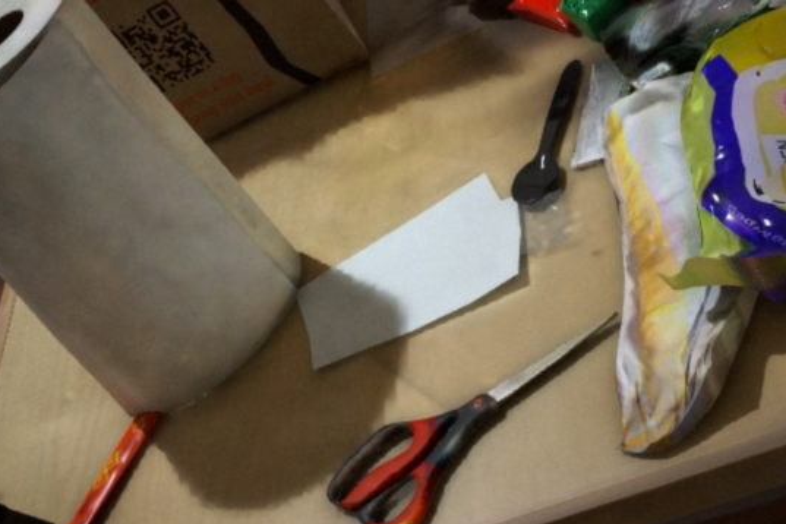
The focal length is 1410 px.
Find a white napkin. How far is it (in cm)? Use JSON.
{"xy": [353, 292], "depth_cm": 100.4}
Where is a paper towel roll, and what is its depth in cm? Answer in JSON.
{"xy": [43, 201], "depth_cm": 89.2}
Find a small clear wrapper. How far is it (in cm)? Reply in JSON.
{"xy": [537, 215], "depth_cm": 94.9}
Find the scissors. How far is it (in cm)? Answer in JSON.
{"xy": [431, 451], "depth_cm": 86.0}
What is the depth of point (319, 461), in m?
0.913
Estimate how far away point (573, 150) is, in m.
0.981
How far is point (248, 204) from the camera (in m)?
1.013
